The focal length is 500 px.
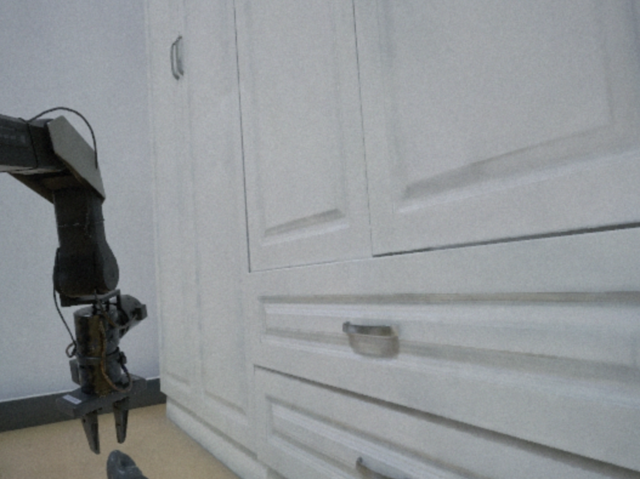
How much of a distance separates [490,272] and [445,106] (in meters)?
0.188

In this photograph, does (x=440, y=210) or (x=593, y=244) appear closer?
(x=593, y=244)

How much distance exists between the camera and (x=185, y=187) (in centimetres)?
137.0

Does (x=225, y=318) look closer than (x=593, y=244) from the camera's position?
No

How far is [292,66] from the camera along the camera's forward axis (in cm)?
83.7

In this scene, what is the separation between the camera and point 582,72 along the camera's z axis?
1.357 feet

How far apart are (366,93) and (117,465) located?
609 mm

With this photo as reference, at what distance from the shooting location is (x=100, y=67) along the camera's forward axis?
186.1cm

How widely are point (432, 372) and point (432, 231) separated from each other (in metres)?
0.156

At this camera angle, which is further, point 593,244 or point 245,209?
point 245,209

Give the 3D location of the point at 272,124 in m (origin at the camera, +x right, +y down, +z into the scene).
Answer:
(-0.085, -0.207, 0.902)

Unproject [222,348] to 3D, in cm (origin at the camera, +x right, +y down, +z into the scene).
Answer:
(-22.1, 24.8, 113.6)

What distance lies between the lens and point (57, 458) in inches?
50.84

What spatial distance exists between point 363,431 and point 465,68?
47.2cm

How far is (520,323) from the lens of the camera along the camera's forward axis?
45.9cm

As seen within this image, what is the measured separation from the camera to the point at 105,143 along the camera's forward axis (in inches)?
72.51

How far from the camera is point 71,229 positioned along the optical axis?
0.675 metres
